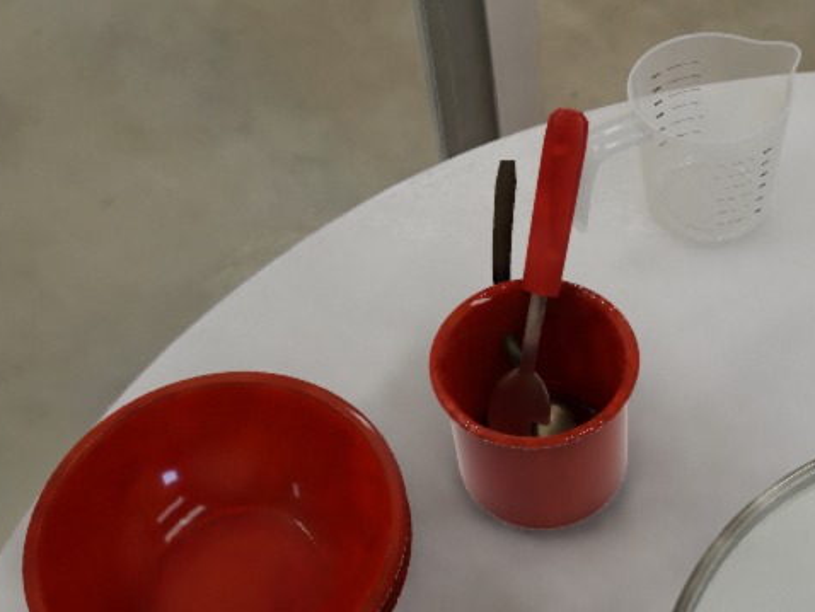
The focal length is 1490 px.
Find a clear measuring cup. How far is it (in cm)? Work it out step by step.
Location: (677, 89)
Edge pixels: (670, 233), (706, 32)
Apparent size = sqrt((706 - 670)^2 + (233 - 32)^2) = 204 px
Actual size: about 10.7 cm
Distance from the camera = focal length * actual size / apparent size = 1490 * 10.7 / 204 = 78.2 cm
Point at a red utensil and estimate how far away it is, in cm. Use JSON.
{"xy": [563, 155], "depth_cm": 65.0}
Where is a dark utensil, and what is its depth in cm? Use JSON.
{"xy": [505, 225], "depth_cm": 68.9}
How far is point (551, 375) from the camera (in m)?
0.722
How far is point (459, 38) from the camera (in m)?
1.173
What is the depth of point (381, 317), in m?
0.783
